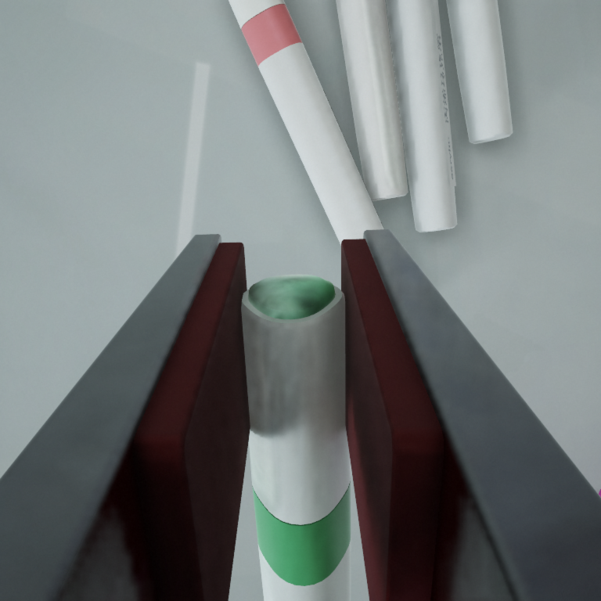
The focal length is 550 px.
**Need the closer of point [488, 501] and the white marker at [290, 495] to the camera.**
It looks like point [488, 501] is nearer.

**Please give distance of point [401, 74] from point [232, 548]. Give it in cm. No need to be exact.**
About 14 cm.

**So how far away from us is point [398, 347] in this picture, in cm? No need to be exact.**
I'd estimate 4 cm.

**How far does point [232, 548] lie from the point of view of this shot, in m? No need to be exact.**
About 0.05 m.

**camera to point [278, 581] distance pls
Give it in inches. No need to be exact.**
The depth is 3 in.

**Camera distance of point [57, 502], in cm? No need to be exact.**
3 cm from the camera.

